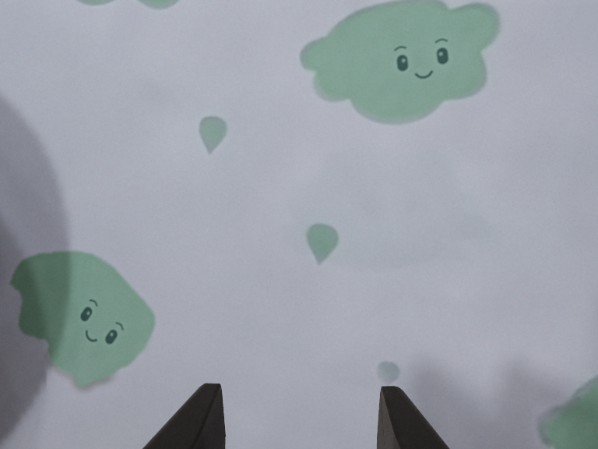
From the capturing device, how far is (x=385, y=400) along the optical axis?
0.10m

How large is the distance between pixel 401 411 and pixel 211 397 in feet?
0.09

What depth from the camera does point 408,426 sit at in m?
0.09

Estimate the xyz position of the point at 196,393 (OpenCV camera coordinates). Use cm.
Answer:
(-1.6, 2.6, 9.7)

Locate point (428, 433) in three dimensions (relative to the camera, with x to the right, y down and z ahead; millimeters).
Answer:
(17, 27, 84)

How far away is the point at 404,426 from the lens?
8.6cm

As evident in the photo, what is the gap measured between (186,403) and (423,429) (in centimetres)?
3.4

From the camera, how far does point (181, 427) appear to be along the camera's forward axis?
0.09m

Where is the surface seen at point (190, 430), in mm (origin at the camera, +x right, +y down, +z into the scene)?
(-14, 27, 84)

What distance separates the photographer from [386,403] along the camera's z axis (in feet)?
0.31

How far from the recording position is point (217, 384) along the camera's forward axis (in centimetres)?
10.1

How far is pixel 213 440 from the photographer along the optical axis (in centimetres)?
9.5

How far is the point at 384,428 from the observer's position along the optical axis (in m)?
0.10

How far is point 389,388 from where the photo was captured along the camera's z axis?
0.10 m

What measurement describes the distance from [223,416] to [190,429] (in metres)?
0.02
